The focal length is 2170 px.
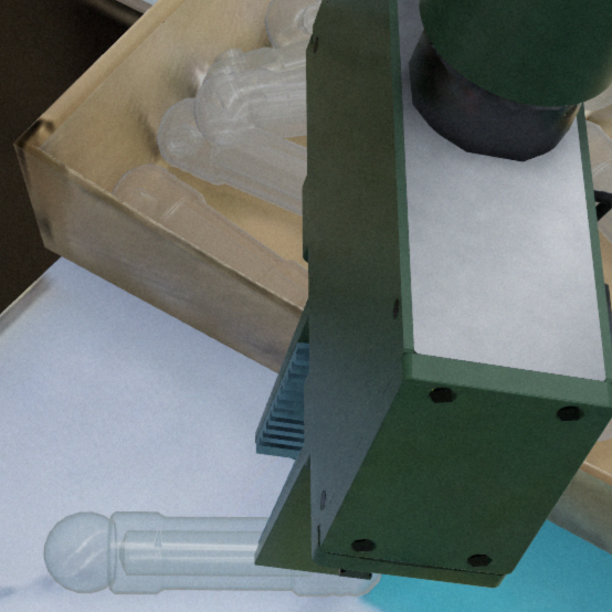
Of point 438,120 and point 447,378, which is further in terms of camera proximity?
point 438,120

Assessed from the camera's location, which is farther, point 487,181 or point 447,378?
point 487,181

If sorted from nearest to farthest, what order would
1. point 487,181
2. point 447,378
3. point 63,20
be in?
1. point 447,378
2. point 487,181
3. point 63,20

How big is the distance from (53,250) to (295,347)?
0.16 meters

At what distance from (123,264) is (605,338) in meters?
0.27

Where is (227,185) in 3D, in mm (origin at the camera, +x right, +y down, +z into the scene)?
(-26, -40, 709)

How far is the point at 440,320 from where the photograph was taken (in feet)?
1.36

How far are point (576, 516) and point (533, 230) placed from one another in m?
0.20

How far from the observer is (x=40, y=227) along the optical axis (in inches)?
27.05

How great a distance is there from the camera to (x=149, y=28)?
68.1cm

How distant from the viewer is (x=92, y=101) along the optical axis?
2.192 ft

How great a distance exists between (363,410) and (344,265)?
48 millimetres

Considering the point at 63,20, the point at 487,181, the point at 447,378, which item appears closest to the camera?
the point at 447,378

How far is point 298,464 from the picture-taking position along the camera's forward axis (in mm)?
530

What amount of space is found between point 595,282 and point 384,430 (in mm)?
53

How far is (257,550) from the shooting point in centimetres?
56.3

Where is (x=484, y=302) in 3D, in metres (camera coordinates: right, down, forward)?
(0.035, -0.001, 0.421)

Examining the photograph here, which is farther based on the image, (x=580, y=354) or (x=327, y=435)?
(x=327, y=435)

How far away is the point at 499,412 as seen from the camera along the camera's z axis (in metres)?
0.41

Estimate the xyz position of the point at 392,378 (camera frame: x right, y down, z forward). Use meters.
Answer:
(0.017, 0.014, 0.414)

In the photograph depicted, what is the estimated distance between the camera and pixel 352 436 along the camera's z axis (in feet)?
1.44

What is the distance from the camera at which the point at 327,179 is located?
501mm

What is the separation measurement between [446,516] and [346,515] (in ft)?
0.07
